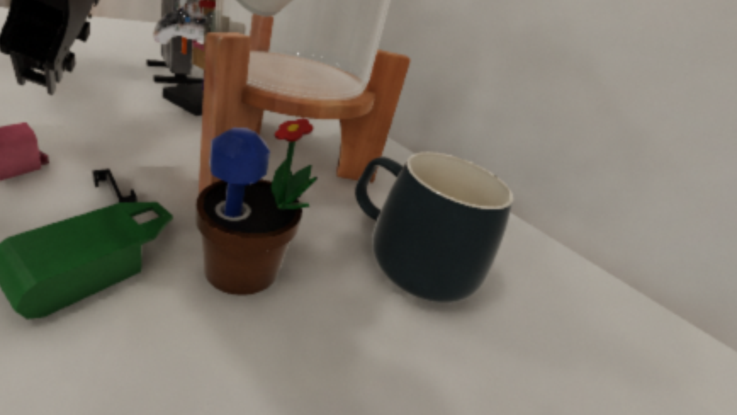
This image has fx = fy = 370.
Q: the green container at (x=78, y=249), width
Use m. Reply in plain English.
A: In reality, the green container at (x=78, y=249) is 0.051 m wide.
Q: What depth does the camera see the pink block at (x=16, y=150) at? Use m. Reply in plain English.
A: The pink block at (x=16, y=150) sits 0.290 m from the camera.
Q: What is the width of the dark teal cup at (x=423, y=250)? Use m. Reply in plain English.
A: Edge to edge, the dark teal cup at (x=423, y=250) spans about 0.121 m.
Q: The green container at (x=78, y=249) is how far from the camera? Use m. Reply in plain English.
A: The distance between the lens and the green container at (x=78, y=249) is 0.215 m.
